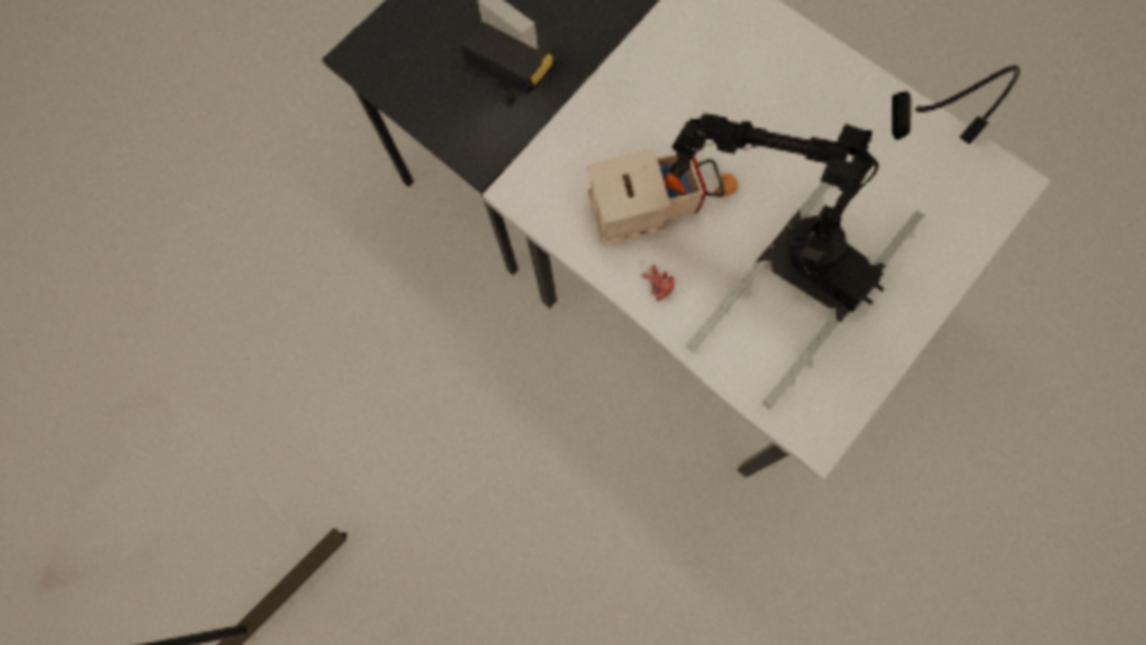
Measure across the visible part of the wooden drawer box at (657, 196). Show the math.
True span ≈ 18.1 cm
Opposite edges: (646, 151), (665, 228)
Span in the image = sqrt((665 - 646)^2 + (228 - 151)^2) = 79 px
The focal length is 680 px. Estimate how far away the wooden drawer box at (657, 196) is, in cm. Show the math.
Distance = focal length * true span / span in the image = 680 * 18.1 / 79 = 155.8 cm
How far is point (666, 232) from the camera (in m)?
1.60
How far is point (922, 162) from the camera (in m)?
1.59
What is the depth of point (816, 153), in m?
1.20
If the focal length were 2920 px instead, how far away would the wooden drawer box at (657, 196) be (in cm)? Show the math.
Distance = focal length * true span / span in the image = 2920 * 18.1 / 79 = 669.0 cm
